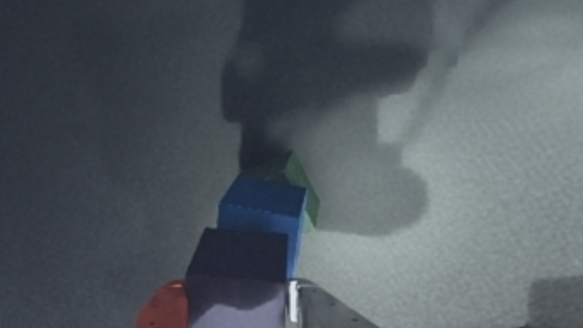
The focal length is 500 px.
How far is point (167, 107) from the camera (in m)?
0.241
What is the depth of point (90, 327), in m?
0.282
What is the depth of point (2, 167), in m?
0.274
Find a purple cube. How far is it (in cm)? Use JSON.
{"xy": [220, 289], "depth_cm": 13.7}
